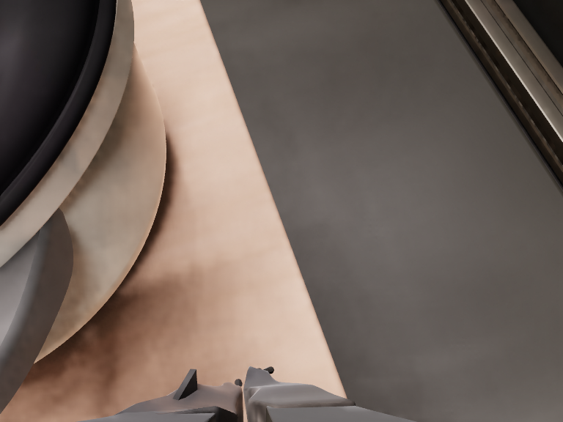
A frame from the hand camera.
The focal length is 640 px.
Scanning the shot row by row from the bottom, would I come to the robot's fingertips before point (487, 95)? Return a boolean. true
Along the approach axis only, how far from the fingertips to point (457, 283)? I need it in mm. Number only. 143
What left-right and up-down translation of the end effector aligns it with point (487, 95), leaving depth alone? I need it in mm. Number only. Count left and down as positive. [-101, -37]
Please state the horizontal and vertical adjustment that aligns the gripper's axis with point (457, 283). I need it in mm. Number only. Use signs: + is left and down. [-77, 34]
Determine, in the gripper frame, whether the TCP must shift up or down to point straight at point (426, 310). down
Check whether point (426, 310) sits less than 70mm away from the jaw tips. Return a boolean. false
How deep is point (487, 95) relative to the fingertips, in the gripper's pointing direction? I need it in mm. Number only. 200
